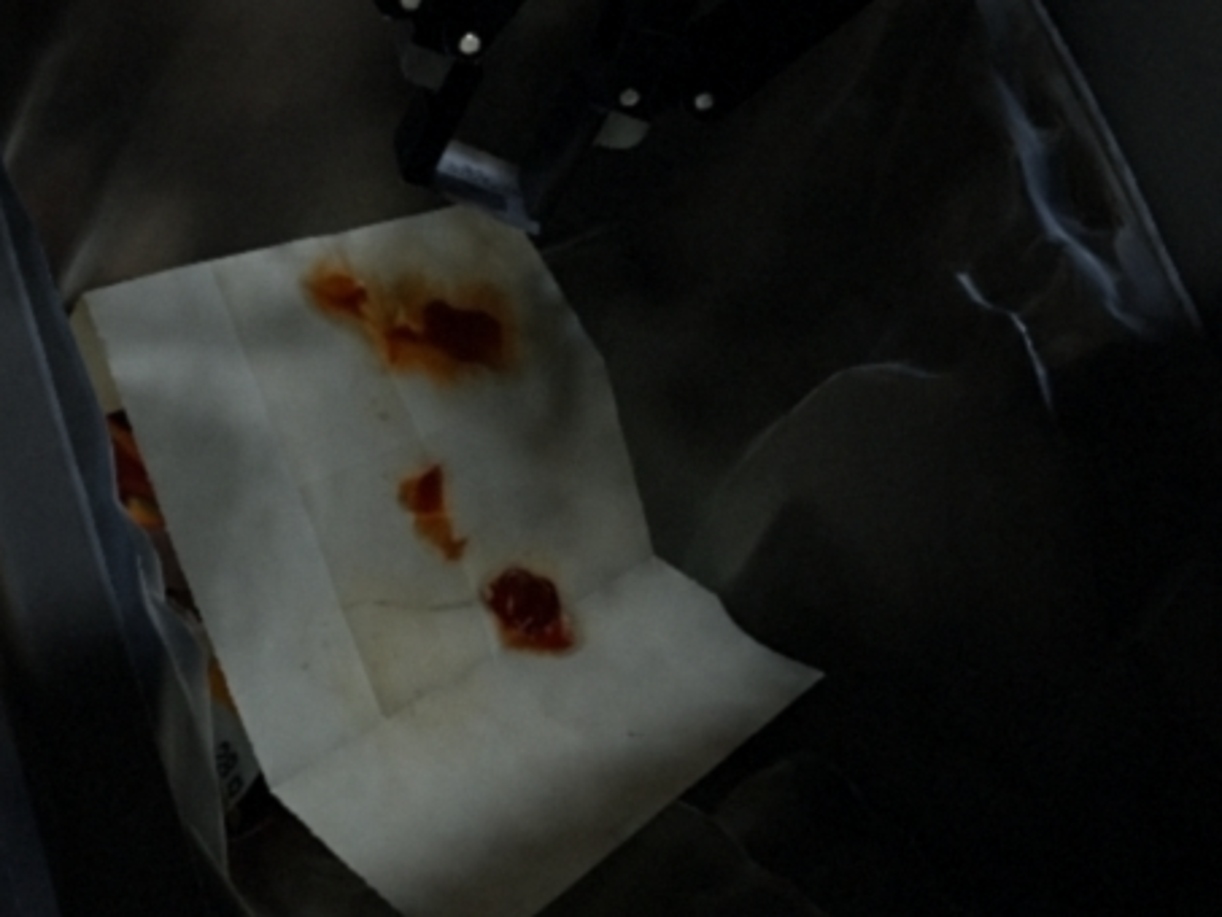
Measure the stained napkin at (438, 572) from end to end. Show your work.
Actual size ≈ 19.8 cm
Opposite edges: (226, 258), (621, 844)
Apparent size = sqrt((621 - 226)^2 + (844 - 258)^2) = 707 px
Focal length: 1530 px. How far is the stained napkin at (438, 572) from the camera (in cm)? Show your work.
Depth = focal length * actual size / apparent size = 1530 * 19.8 / 707 = 42.8 cm
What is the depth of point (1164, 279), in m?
0.48
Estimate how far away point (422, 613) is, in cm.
45.2
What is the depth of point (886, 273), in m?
0.49
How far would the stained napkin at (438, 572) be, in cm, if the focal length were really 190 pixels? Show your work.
Depth = focal length * actual size / apparent size = 190 * 19.8 / 707 = 5.3 cm
